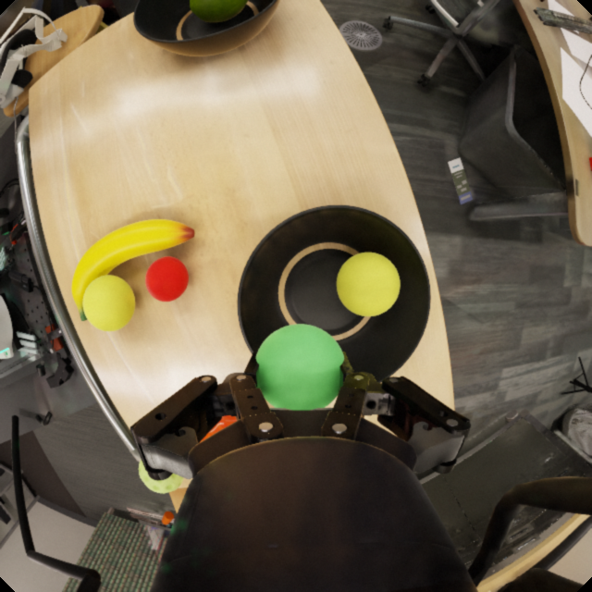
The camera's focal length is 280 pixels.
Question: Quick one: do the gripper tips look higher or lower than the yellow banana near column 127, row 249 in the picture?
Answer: lower

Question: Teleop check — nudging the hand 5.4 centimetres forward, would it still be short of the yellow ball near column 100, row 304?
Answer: no

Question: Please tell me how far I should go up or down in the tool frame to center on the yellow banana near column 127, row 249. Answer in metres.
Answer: up by 0.083 metres

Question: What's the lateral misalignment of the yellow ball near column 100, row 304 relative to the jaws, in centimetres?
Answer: left by 19.5 centimetres

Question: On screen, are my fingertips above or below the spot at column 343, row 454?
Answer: above

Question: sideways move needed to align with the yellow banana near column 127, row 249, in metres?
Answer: left by 0.172 metres

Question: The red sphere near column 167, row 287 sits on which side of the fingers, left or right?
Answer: left

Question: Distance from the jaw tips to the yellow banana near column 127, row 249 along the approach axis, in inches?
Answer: 2.6 inches

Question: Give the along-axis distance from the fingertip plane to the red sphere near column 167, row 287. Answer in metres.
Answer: 0.058 metres

